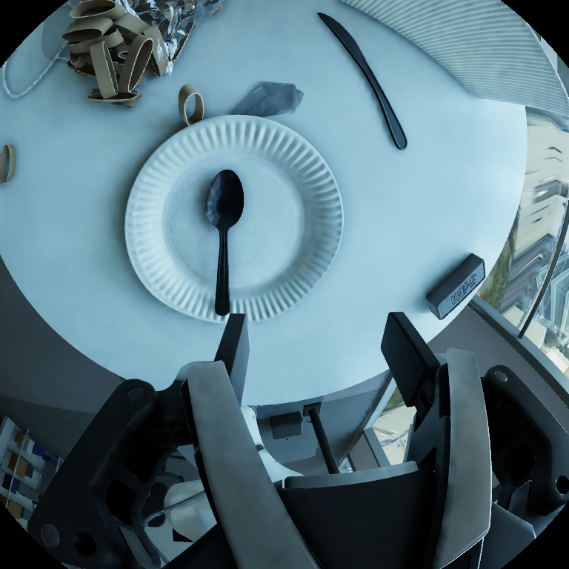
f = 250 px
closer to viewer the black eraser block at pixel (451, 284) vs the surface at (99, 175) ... surface at (99, 175)
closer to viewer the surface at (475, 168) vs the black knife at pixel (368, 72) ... black knife at pixel (368, 72)
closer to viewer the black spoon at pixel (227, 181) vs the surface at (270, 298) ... black spoon at pixel (227, 181)
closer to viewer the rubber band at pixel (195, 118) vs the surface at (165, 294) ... rubber band at pixel (195, 118)
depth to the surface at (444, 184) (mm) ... 268
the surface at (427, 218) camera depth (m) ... 0.289
